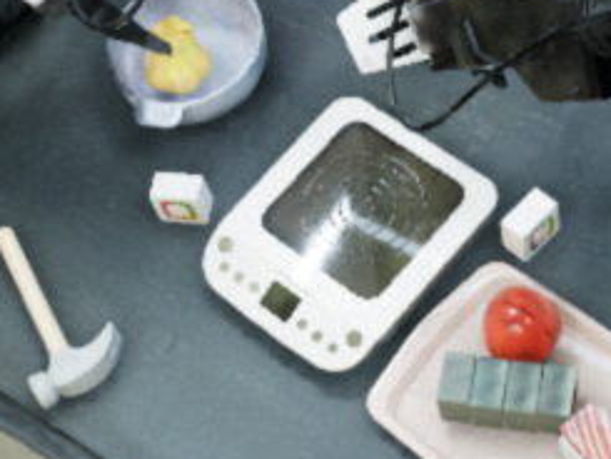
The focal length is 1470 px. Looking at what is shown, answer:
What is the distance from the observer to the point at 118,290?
3.625 ft

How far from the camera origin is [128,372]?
1.070 meters

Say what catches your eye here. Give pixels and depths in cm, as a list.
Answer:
- white stove (345, 183): 107.4 cm

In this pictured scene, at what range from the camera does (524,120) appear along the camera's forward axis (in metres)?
1.113

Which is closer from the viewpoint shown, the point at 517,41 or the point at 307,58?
the point at 517,41

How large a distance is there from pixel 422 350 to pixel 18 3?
0.456m

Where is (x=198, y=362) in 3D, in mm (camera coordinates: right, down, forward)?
(-78, 97, 1064)

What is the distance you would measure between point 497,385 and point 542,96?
0.237 m

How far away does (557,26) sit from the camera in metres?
0.779

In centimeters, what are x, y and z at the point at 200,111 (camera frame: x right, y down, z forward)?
(-7.9, -8.9, 112.0)

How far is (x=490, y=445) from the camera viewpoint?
99.1 centimetres

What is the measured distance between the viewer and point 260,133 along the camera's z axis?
1.150 m

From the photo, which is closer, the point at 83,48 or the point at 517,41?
the point at 517,41

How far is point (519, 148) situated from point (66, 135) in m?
0.361

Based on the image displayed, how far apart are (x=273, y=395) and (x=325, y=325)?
0.212ft

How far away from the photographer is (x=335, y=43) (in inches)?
46.42

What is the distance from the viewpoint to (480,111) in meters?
1.124
